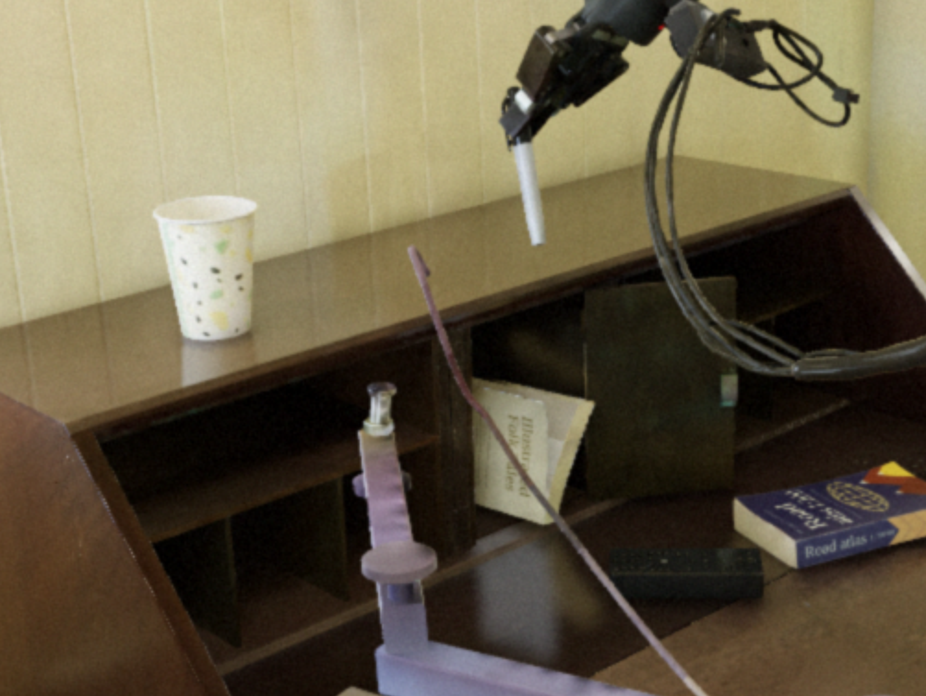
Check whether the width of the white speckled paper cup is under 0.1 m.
Yes
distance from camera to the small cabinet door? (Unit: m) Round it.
1.7
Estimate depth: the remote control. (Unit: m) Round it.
1.5
